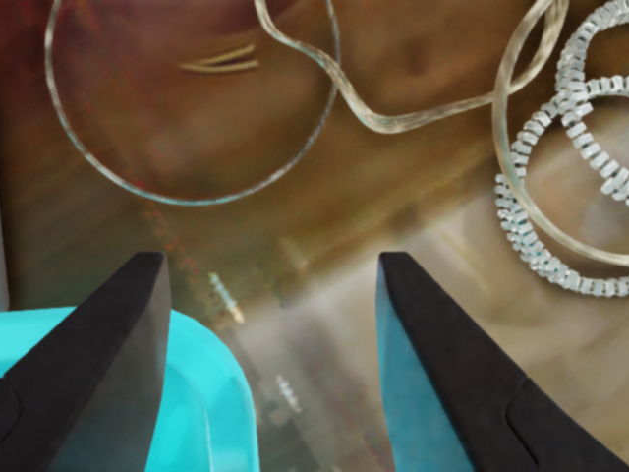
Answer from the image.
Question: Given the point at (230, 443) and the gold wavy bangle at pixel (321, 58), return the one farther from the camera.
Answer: It would be the gold wavy bangle at pixel (321, 58).

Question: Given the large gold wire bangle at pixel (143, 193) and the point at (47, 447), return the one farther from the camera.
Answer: It would be the large gold wire bangle at pixel (143, 193).

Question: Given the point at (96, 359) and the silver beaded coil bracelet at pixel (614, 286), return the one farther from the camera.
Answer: It would be the silver beaded coil bracelet at pixel (614, 286).

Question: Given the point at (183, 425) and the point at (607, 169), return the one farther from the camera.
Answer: It would be the point at (183, 425).

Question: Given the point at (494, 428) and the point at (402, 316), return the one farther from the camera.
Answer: It would be the point at (402, 316).

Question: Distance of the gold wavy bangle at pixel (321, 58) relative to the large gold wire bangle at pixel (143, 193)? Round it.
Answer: Straight line: 7 centimetres.

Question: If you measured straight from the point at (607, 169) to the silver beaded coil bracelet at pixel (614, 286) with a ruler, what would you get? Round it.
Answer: Around 4 centimetres.

